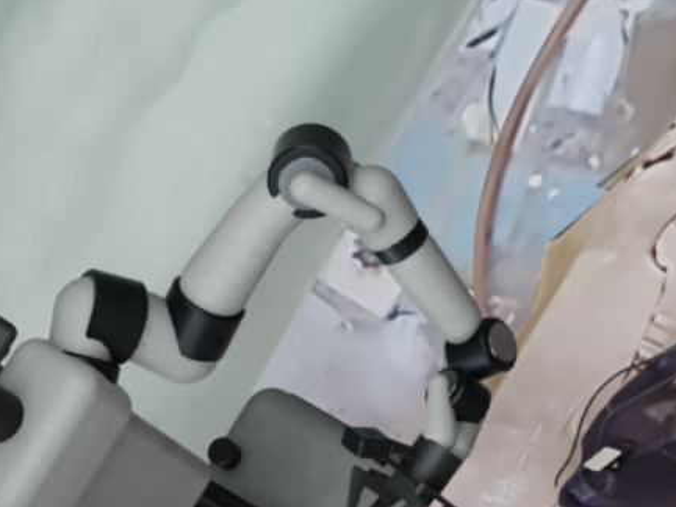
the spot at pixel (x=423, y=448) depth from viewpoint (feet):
12.0
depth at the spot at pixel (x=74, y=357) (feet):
12.0
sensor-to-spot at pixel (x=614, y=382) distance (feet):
12.8
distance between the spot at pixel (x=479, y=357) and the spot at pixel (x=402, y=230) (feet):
0.6
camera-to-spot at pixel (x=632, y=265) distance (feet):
13.0
